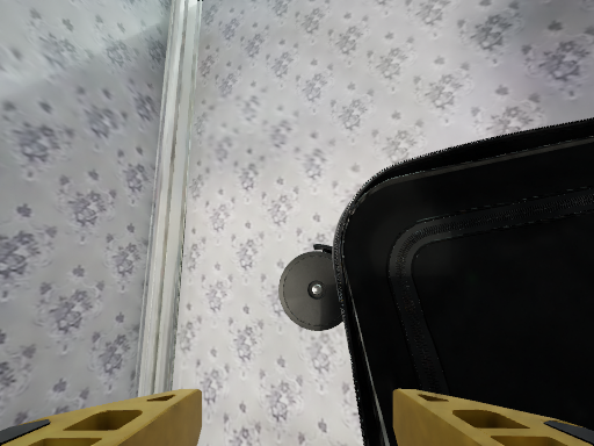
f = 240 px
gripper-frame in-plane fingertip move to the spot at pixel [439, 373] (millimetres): right 73 / down 19
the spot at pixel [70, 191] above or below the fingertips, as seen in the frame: above
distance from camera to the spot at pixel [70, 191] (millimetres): 305
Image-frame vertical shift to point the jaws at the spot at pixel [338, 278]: up
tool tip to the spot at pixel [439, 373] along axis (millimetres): 48
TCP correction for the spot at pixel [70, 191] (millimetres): left 287 / up 100
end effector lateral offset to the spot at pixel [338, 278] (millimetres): right 22
